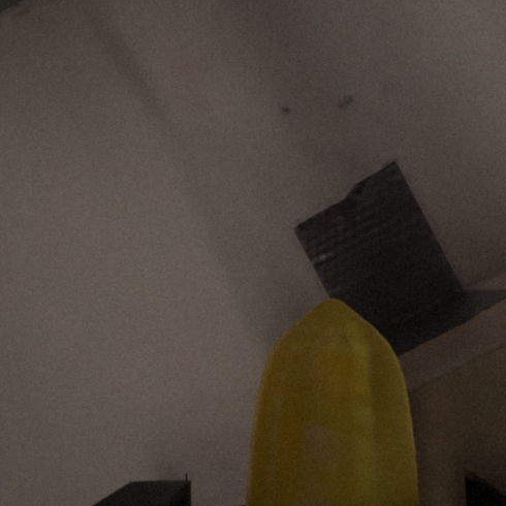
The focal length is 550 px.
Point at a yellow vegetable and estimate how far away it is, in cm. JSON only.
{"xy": [338, 404], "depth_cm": 8.9}
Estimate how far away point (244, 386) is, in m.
0.223
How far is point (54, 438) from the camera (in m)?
0.222
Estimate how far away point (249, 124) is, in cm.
22.4
